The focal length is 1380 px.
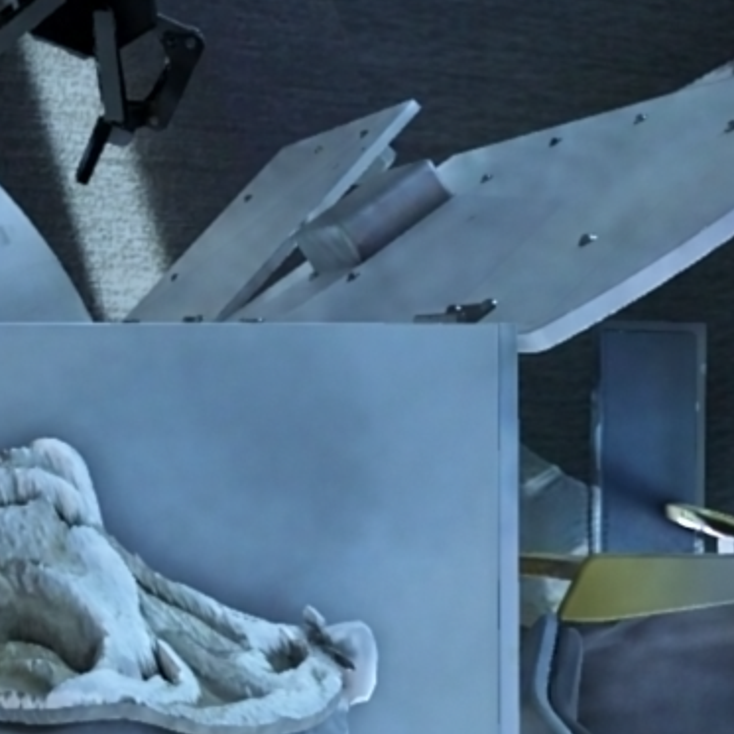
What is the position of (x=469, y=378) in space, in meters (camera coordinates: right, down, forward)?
(0.041, 0.005, 0.549)

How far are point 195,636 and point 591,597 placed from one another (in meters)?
1.301

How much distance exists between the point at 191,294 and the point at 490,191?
0.348 meters

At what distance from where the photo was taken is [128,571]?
47.3 centimetres

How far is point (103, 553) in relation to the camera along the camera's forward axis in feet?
1.538

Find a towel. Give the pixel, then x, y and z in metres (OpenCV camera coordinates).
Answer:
(6, 614), at (-0.113, 0.078, 0.445)

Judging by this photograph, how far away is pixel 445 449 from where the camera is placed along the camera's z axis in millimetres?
545

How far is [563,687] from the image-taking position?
1573mm

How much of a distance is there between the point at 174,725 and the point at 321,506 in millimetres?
115

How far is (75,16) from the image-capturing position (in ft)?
2.443

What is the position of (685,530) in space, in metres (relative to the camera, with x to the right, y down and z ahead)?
(0.571, 0.293, 2.462)

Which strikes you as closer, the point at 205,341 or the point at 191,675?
the point at 191,675

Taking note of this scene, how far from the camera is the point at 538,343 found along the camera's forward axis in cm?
55.3

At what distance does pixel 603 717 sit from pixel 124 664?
5.247 feet

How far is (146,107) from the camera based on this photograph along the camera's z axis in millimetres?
776

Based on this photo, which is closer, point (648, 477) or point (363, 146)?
point (363, 146)

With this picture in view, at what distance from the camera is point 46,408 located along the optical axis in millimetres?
484

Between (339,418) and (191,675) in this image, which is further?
(339,418)
